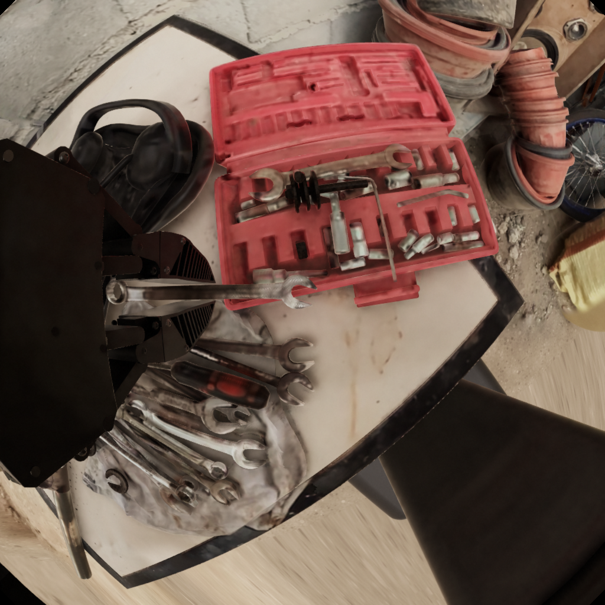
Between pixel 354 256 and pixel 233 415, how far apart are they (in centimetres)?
16.9

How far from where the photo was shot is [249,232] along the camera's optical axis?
22.7 centimetres

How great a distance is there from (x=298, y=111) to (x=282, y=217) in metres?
0.114

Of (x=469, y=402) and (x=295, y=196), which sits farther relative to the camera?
(x=469, y=402)

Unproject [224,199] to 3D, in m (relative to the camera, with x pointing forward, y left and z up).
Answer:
(0.230, 0.067, 0.089)

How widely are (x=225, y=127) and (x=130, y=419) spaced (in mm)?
294

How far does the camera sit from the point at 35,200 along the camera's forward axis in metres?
0.044

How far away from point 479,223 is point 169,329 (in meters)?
0.262

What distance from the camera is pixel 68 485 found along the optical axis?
0.224m

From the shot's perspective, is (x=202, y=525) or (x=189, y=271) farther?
(x=202, y=525)

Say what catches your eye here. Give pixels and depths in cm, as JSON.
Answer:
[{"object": "wide socket", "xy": [395, 182], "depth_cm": 22.3}, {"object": "silver open end wrench", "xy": [158, 422], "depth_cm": 22.9}, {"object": "seat post", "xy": [64, 494], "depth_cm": 21.4}, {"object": "thin shiny wrench", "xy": [181, 493], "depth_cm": 21.1}]

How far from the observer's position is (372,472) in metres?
0.607

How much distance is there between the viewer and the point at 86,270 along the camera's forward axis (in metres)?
0.064

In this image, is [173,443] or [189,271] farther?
[173,443]

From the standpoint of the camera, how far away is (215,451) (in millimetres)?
230

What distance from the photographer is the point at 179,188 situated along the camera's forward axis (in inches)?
8.94

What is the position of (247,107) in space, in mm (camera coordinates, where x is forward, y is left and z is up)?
(238, 55, 195)

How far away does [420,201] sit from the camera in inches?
8.68
